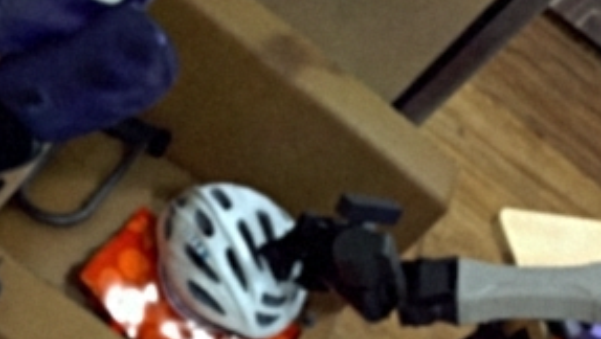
Operator: Is the dark u-shaped bar at (128, 130) nearer than 4 m to the camera or not?
Robot: yes
Operator: What's the z-distance of the spot at (158, 208) from the camera?
Robot: Estimated at 2.04 m.
Operator: Range to the white helmet at (233, 229)?
Robot: It's 1.88 m away.
Operator: What's the extra depth of the spot at (243, 68) beyond the spot at (21, 160)?
Robot: Around 0.64 m deeper.
Operator: The spot at (210, 243) is how far from the camera?
Robot: The depth is 1.87 m.
Operator: The spot at (250, 256) — depth?
Robot: Approximately 1.87 m.
Operator: If I'm looking through this camera, how far away is the spot at (223, 327)?
Robot: Around 1.88 m.
